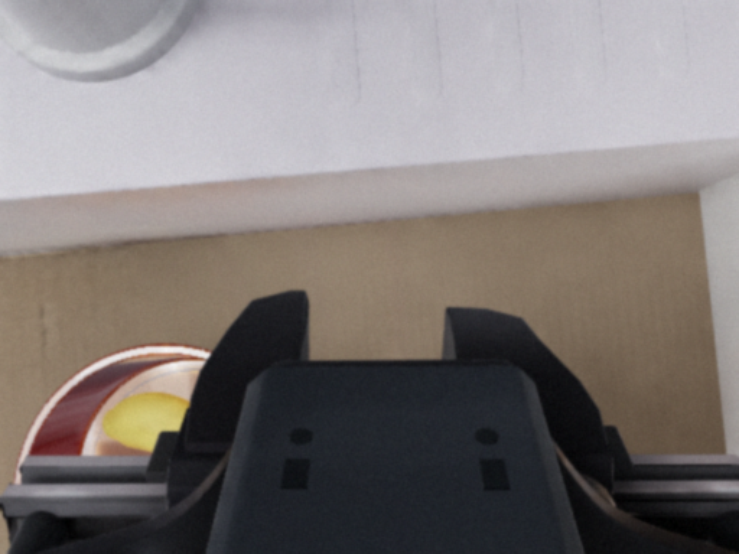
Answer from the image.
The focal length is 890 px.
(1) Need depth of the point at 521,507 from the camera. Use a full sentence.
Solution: The distance between the lens and the point at 521,507 is 0.069m.
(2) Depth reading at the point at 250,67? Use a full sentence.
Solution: The image puts the point at 250,67 at a depth of 0.199m.
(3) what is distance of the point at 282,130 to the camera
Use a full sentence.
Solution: The point at 282,130 is at a depth of 0.198m.
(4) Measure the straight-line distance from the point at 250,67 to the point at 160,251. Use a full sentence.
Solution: A string stretched from the point at 250,67 to the point at 160,251 would measure 0.113m.
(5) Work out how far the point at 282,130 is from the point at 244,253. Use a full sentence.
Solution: The distance separating the point at 282,130 and the point at 244,253 is roughly 0.101m.
